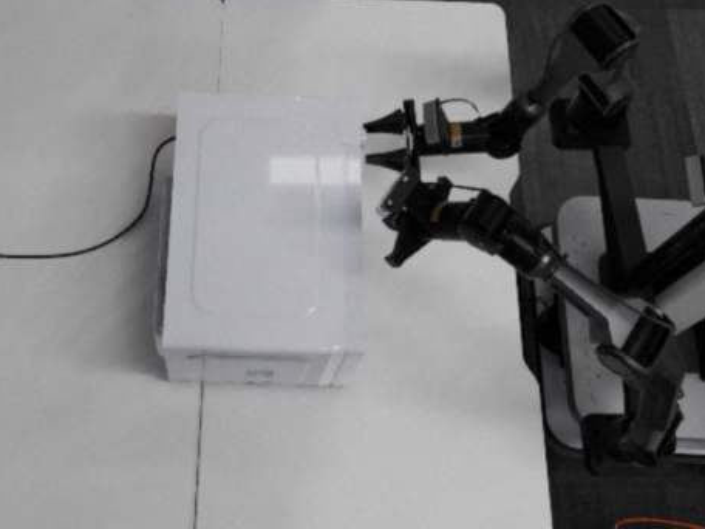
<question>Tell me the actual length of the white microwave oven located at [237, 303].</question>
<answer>0.49m or so.</answer>
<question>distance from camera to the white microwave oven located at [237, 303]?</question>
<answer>Close to 1.51m.</answer>
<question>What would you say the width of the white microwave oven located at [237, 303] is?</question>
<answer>Probably around 0.33m.</answer>
